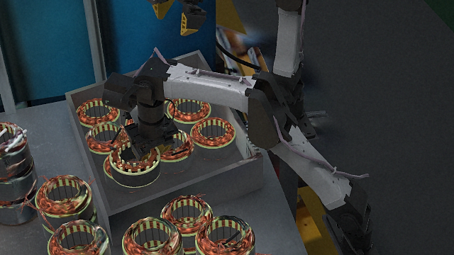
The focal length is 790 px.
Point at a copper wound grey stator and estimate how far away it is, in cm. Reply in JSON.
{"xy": [120, 173], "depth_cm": 172.9}
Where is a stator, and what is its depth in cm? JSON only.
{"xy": [213, 127], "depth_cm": 200.0}
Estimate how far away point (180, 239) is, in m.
1.486
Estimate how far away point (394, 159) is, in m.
2.996
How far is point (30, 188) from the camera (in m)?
1.778
